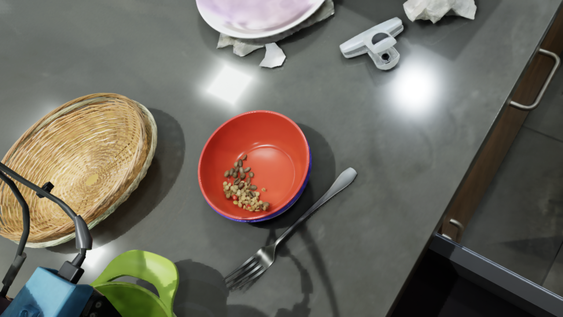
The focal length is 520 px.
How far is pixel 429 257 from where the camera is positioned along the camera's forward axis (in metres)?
0.680

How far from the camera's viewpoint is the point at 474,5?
0.683 metres

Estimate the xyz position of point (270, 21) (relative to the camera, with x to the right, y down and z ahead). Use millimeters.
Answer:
(-16, -198, 757)

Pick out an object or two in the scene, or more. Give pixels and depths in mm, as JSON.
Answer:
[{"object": "white plastic gadget", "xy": [379, 48], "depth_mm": 648}, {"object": "silver fork", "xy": [346, 176], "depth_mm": 633}, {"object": "tan wicker basket", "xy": [69, 134], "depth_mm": 714}]

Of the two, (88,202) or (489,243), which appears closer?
(88,202)

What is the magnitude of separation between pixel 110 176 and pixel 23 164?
0.381 ft

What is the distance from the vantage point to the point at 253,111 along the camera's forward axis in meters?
0.641

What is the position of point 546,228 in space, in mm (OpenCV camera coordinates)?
(726, 192, 1425)

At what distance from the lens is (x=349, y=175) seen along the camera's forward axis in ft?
2.075

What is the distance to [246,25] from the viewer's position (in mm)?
762

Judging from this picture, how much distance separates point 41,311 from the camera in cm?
33.5

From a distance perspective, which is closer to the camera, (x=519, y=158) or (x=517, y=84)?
(x=517, y=84)

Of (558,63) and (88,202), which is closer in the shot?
(88,202)

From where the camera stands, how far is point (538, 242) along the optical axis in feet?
4.646

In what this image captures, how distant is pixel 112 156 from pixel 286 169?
0.248 metres

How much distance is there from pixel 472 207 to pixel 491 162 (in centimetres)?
15.4

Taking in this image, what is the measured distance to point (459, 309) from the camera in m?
0.656

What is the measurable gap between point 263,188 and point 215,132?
0.091 m
